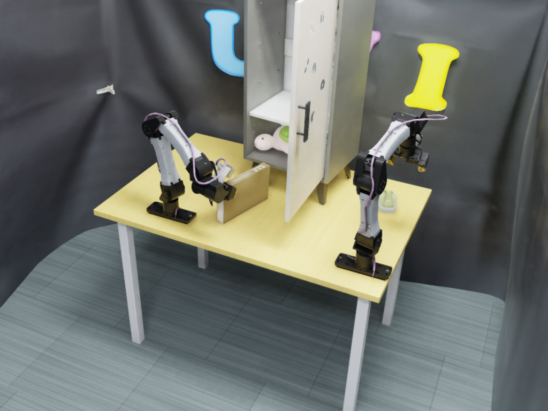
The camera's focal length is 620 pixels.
How far is the spot at 134,400 from me, looking through this camera? From the lens, the spot at 134,400 is about 8.7 ft away.
In this photo, does the book at 227,211 lie less than 4 ft from the point the shot was taken from? Return a boolean. false
From the camera, how far is the spot at 303,83? The depth of the spot at 303,83 is 6.6 ft.
what is the distance from camera to the spot at 91,109 minus the distance to the spot at 159,141 Relative to the spot at 159,141, the spot at 91,109 is further back by 2.6 ft.
How far is the book at 227,211 away from the spot at 159,141? The straight-line distance between the book at 227,211 and the spot at 159,141 is 1.2 ft.
Find the depth of the spot at 516,155. The camera's distance to the spot at 516,155 comes out to 9.0 ft.
Tell me the distance from the viewpoint to the spot at 208,338. The spot at 208,338 appears at a camera distance of 9.8 ft.
What's the camera depth reading for the spot at 79,84? In camera coordinates, the spot at 79,84 has a depth of 9.8 ft.
